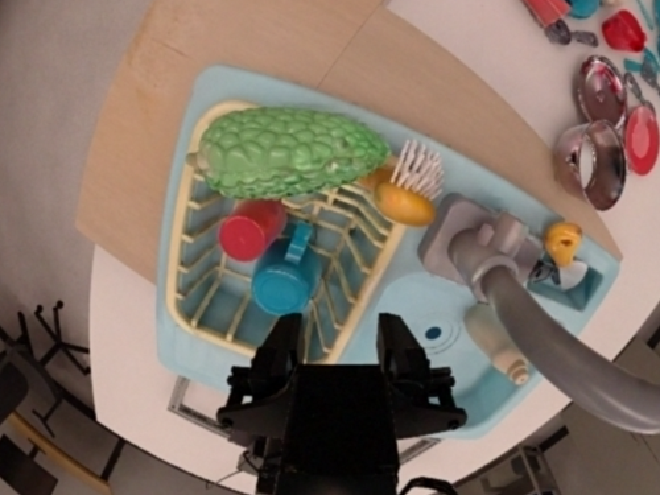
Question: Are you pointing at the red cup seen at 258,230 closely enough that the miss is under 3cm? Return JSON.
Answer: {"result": false}

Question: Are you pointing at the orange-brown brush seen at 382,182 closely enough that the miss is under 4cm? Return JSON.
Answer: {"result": false}

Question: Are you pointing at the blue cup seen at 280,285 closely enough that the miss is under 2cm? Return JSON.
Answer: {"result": false}

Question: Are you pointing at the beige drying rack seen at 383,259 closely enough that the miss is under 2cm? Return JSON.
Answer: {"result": false}

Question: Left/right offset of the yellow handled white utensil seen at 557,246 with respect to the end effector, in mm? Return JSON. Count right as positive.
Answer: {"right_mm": 150}

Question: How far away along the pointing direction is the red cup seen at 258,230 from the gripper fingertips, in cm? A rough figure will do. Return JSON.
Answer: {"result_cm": 4}

